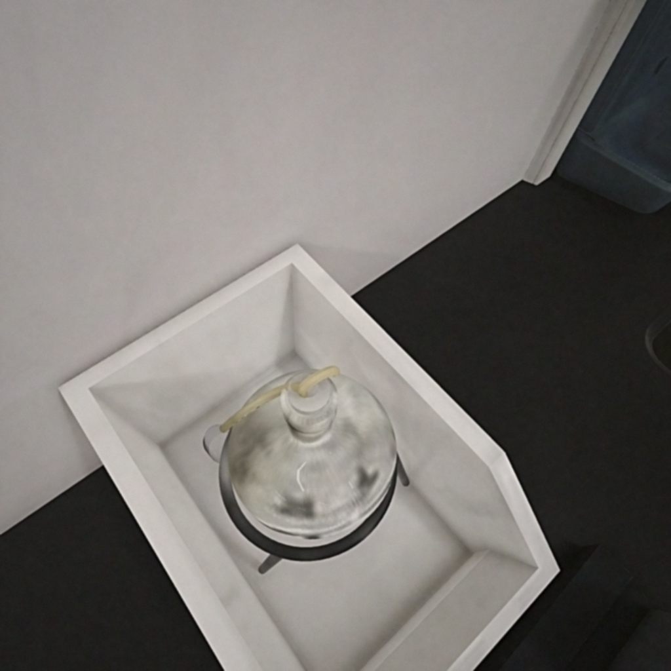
distance from camera to the dark tripod stand near (291, 554) (inches) = 7.6
distance from camera to the clear glass vessel near (277, 467) (inches) = 6.9
distance from camera to the spot at pixel (120, 657) (inches) = 11.0
distance from camera to the spot at pixel (443, 591) (inches) = 11.2
distance from camera to the spot at pixel (308, 274) (inches) = 10.9
distance from camera to the spot at pixel (295, 359) (inches) = 14.6
depth to the spot at pixel (252, 319) (inches) = 11.7
